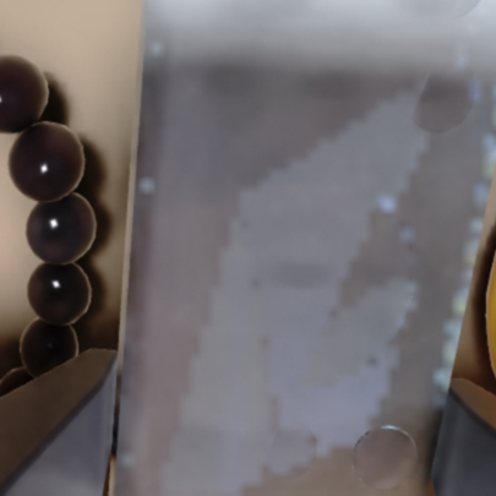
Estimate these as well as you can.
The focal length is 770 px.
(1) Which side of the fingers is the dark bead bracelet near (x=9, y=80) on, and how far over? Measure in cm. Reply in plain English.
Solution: To be in line with the dark bead bracelet near (x=9, y=80), the fingertips should slide 3.7cm to the left.
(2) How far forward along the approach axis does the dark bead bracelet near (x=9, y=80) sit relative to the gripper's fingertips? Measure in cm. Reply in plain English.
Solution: Along the gripper's pointing direction, the dark bead bracelet near (x=9, y=80) lies ahead of the fingertips by 1.6cm.
